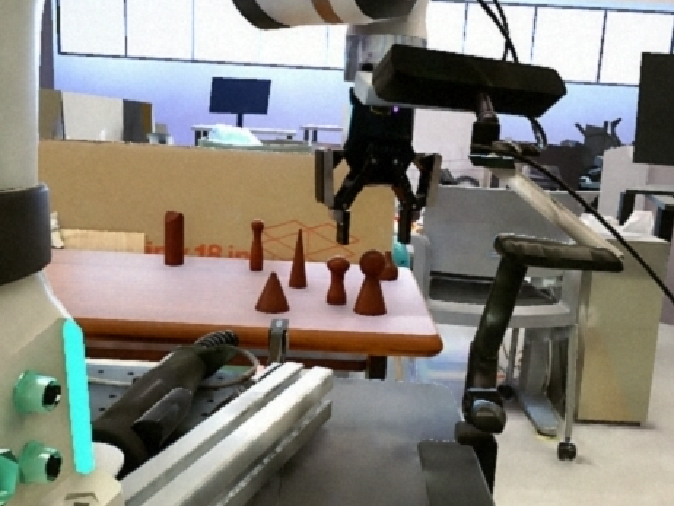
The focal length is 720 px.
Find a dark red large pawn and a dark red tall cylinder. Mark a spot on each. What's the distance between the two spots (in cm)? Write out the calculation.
Dark red large pawn: pixel (371, 260), depth ~ 80.4 cm
Dark red tall cylinder: pixel (175, 232), depth ~ 99.2 cm
Difference in the image plane ~ 26.6 cm
Depth difference = 99.2 - 80.4 = 18.8 cm
Distance = sqrt(difference in the image plane**2 + depth difference**2) = sqrt(26.6**2 + 18.8**2) = 32.6 cm
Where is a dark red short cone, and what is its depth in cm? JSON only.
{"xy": [277, 298], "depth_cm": 80.6}
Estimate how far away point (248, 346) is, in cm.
75.1
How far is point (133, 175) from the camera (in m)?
1.097
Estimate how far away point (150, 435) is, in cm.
43.2
